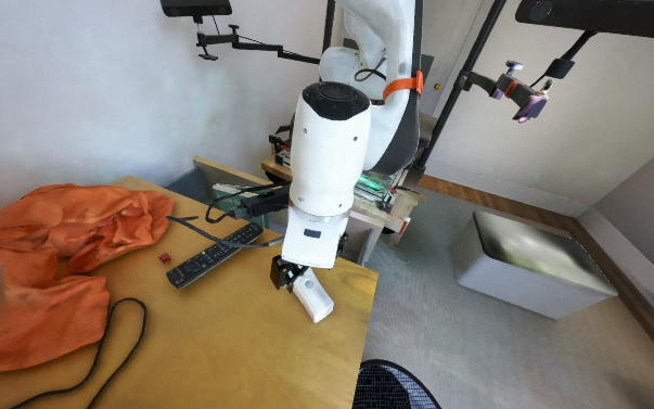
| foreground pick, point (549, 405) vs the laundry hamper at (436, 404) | laundry hamper at (436, 404) |
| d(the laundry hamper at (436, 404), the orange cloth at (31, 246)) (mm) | 1008 |
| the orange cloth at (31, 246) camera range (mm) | 371 |
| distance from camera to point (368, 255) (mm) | 836 |
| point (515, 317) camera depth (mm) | 1322 |
